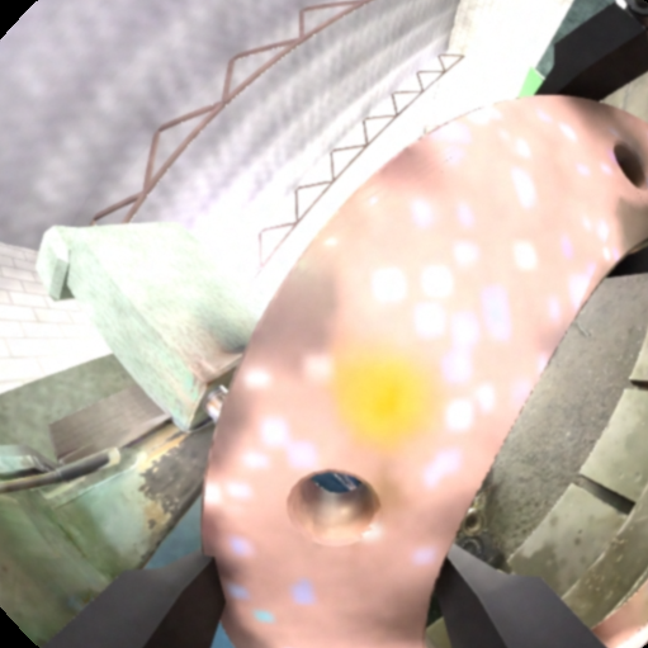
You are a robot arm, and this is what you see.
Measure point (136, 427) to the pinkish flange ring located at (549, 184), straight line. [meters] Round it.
Around 0.71 m, point to point.

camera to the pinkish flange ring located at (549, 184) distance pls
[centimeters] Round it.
About 5 cm.

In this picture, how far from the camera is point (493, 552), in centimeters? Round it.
Approximately 102 cm.

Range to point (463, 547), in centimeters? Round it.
The depth is 107 cm.

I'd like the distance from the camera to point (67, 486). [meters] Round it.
It's roughly 0.36 m from the lens.

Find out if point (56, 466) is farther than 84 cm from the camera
no

